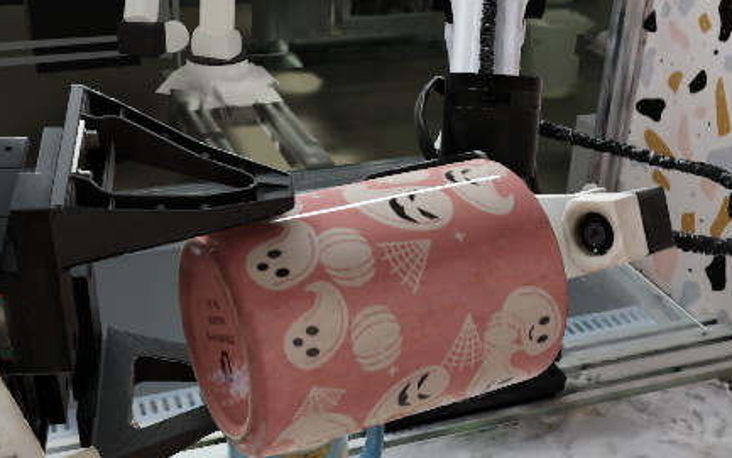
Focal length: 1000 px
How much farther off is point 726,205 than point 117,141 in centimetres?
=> 69.8 centimetres
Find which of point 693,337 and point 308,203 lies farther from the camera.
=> point 693,337
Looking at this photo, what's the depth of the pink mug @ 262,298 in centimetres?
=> 30.7 centimetres
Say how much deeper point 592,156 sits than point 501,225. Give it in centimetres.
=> 86.1 centimetres
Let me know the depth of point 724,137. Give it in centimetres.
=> 101.6 centimetres
